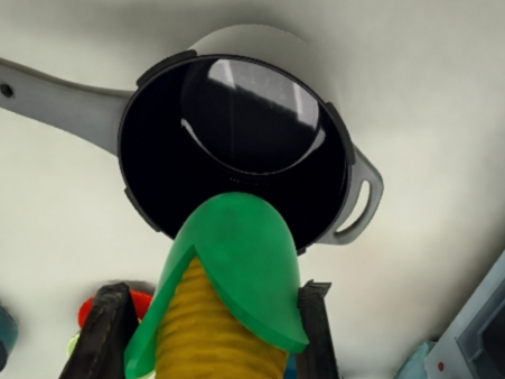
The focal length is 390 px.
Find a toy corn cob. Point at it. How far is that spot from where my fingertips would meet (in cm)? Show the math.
Where the fingertips would meet: pixel (216, 308), depth ≈ 11.7 cm
Toy corn cob: pixel (190, 335), depth ≈ 9.6 cm
Forward = object depth - fingertip depth = 9.6 - 11.7 = -2.1 cm
Right of the fingertips ≈ -0.4 cm
Down from the fingertips ≈ 0.2 cm
Straight-line distance = sqrt(forward^2 + right^2 + down^2) = sqrt((-2.1)^2 + (-0.4)^2 + 0.2^2) = 2.1 cm
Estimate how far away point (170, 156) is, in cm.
24.6
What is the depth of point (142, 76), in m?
0.166
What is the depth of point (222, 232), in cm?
11.0
